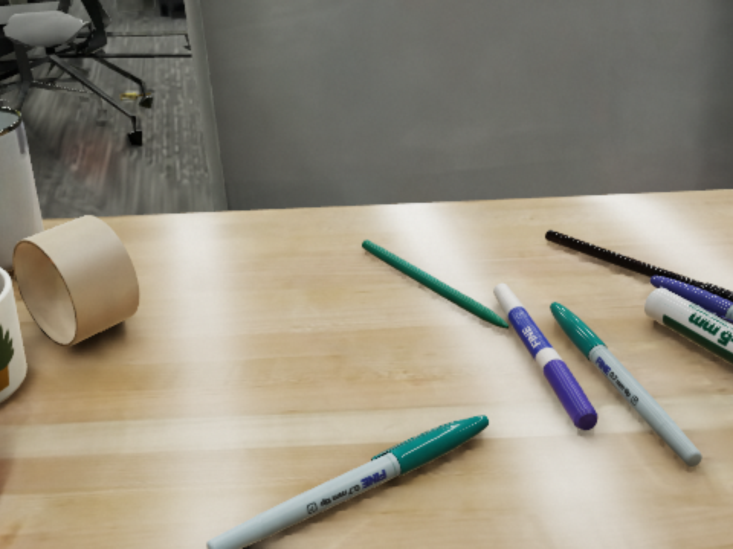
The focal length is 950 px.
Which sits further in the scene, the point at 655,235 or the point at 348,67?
the point at 348,67

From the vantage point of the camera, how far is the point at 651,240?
2.031ft

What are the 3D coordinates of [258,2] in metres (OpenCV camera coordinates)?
(-0.216, -0.546, 1.895)

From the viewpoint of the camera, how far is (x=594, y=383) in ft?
1.564

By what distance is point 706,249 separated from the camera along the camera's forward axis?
604 mm

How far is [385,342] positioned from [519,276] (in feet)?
0.360

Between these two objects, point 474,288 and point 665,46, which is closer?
point 474,288

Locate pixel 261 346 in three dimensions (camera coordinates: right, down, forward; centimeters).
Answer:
(-5.8, 4.0, 52.3)

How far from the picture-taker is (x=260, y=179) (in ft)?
6.899

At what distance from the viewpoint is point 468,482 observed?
414 millimetres

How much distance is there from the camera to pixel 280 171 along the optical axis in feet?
6.745

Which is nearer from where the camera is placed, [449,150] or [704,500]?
[704,500]

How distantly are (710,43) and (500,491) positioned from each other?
3.879ft

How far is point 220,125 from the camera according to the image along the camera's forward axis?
82.99 inches

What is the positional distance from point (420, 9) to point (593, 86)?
34.5cm

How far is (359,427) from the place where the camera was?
0.453m

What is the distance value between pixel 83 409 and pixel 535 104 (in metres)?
1.275
